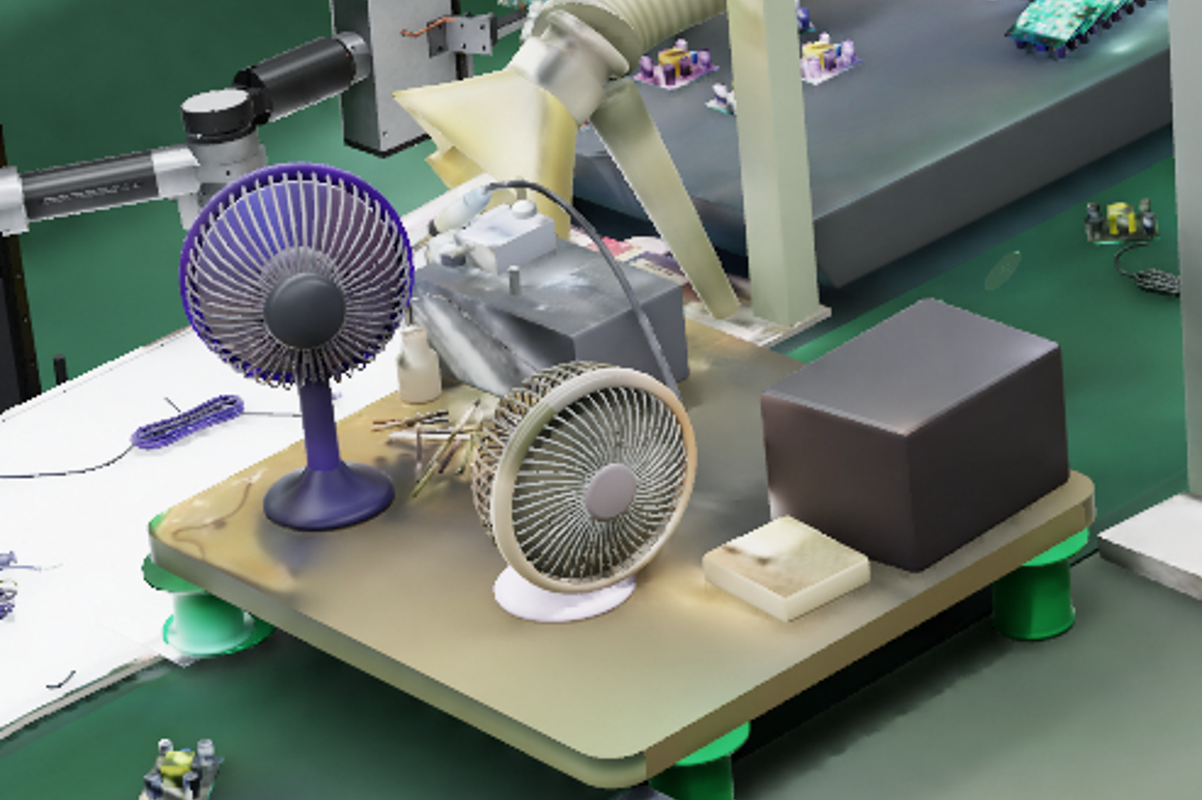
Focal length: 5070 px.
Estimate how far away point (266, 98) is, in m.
3.581
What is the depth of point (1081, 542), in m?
3.188
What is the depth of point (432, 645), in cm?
309.0
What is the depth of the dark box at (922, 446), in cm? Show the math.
Real span ≈ 15.3 cm
Edges: (858, 334), (975, 538)
Span in the image = √((975 − 858)² + (538 − 334)²) = 235 px
Distance = focal length × real span / span in the image = 5070 × 15.3 / 235 = 330.1 cm
